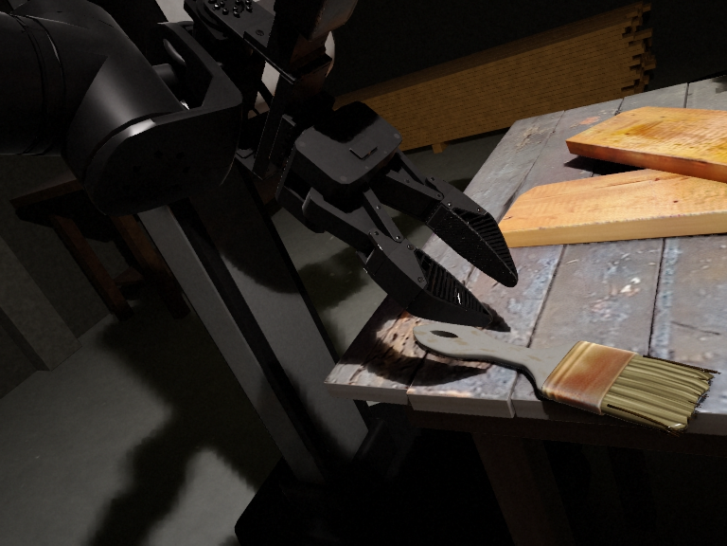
Q1. Camera distance of the wooden plank at 700,145?
A1. ~501 mm

Q2. How much distance separates the camera from the grey handled paint brush at 667,397?
A2. ~313 mm

Q3. Compute the depth of the spot at 683,542 in camera coordinates.
A3. ~1047 mm

Q4. What distance is the spot at 609,181 from the camera at?
A4. ~548 mm

Q5. Could you work out the distance between the wooden plank at 700,145 and the grey handled paint brush at 667,397?
A5. ~294 mm

Q6. Is the spot at 435,514 at a shallower depth than the spot at 673,209? Write 1 for yes and 0 for no.
A6. 0

Q7. Is the spot at 4,153 nearer to the point the photo was taken from than the spot at 710,504? Write 1 for yes and 0 for no.
A7. 1

Q8. Along the viewing direction, how far away is the spot at 292,101?
A8. ~362 mm

